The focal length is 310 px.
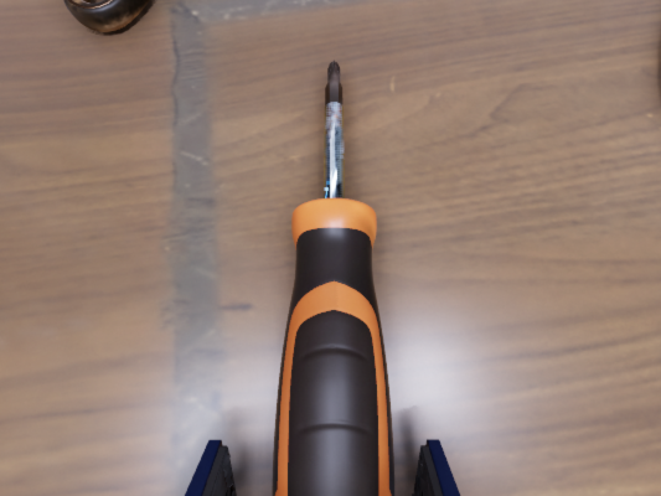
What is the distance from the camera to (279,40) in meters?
0.16

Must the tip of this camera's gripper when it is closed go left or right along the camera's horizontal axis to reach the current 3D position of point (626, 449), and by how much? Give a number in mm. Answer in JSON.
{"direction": "right", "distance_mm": 110}

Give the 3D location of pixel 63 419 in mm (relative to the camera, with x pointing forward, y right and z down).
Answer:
(119, -100, 64)

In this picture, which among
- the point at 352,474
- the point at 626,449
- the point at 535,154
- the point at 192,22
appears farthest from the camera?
the point at 192,22

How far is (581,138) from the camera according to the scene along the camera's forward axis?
0.15 m

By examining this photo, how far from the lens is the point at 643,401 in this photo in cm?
11.8

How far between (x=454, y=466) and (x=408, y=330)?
0.05 m

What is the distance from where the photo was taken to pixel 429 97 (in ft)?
0.50

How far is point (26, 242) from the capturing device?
0.14 m

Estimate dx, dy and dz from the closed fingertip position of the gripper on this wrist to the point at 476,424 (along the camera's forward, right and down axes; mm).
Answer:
(17, 56, -5)

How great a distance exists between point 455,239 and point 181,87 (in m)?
0.15

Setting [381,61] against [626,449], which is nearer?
[626,449]

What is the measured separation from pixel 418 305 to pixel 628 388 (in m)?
0.08

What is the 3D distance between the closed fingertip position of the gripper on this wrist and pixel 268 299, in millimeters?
62

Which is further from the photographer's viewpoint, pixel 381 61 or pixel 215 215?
pixel 381 61

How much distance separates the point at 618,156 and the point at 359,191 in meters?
0.12

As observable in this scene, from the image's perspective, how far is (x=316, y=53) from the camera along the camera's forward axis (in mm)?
161

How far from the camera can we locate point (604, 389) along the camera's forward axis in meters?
0.12

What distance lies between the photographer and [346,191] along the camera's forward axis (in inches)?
5.56

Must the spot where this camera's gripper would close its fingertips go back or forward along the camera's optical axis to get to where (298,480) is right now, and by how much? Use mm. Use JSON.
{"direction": "back", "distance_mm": 17}

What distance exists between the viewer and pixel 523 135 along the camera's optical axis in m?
0.15

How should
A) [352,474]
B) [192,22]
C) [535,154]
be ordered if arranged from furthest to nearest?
[192,22], [535,154], [352,474]

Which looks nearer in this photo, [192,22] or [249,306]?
[249,306]

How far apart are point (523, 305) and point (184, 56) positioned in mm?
199

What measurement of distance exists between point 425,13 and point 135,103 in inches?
6.16

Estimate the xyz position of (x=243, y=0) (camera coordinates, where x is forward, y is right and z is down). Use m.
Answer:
(0.171, -0.047, -0.134)

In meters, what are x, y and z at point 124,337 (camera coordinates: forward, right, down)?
(0.126, -0.082, 0.036)
